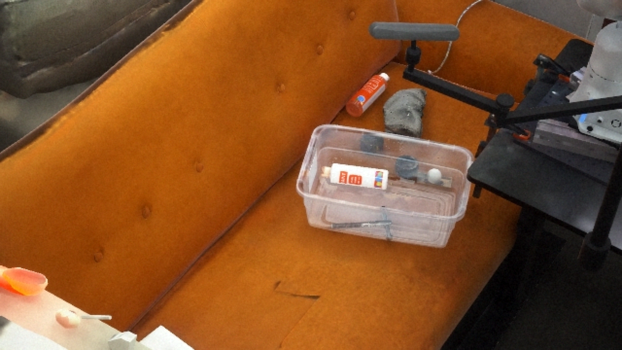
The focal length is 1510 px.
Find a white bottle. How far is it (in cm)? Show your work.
Position in the image: (364, 177)
Edge pixels: (330, 172), (387, 179)
Size in the image = √((387 − 330)² + (179 − 172)²) = 57 px
Actual size ≈ 14.3 cm
Depth = focal length × actual size ÷ size in the image = 1510 × 14.3 ÷ 57 = 378.8 cm
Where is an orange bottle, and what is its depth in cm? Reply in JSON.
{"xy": [361, 102], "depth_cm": 395.4}
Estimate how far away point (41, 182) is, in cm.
315.6
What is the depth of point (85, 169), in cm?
323.6
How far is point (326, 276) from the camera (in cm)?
354.7
